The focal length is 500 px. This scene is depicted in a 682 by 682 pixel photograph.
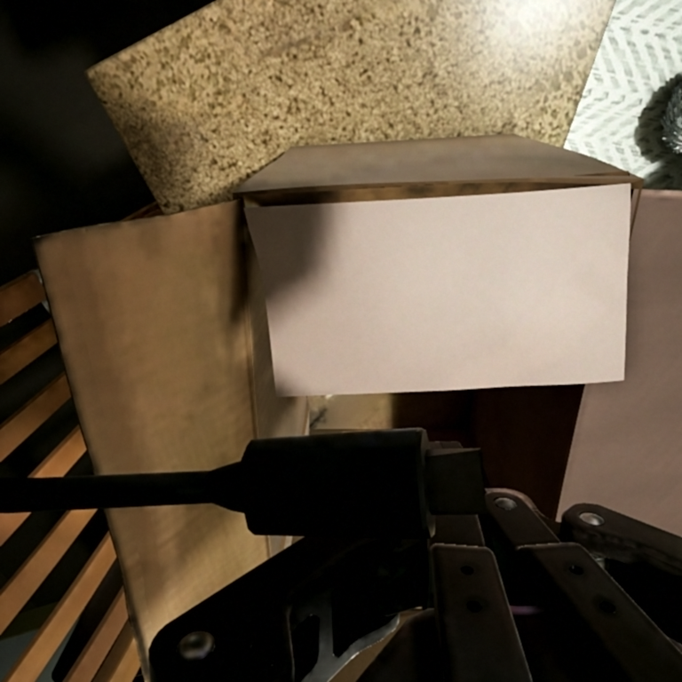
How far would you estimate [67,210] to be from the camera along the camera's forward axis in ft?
4.087

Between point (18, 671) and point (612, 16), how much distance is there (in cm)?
73.9

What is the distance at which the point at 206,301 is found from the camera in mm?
199

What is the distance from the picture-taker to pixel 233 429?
0.232 m

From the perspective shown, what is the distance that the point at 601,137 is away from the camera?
358 mm

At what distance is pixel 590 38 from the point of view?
0.333 metres

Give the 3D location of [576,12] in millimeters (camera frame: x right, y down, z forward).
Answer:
(153, -213, 327)

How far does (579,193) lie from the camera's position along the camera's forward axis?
19.3 cm

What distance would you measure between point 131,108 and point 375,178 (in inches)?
9.57

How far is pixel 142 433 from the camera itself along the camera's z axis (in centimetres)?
18.9

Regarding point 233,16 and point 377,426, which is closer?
point 233,16

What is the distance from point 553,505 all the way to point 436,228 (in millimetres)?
171

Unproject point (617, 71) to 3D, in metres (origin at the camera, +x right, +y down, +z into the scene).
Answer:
(0.187, -0.182, 0.340)

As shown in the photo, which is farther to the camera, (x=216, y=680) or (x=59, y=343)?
(x=59, y=343)

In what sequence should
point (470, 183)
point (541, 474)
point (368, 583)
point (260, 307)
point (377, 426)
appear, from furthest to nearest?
point (377, 426) > point (541, 474) > point (260, 307) > point (470, 183) > point (368, 583)

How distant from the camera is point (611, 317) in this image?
203 millimetres

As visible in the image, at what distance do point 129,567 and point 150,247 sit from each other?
12.7 centimetres
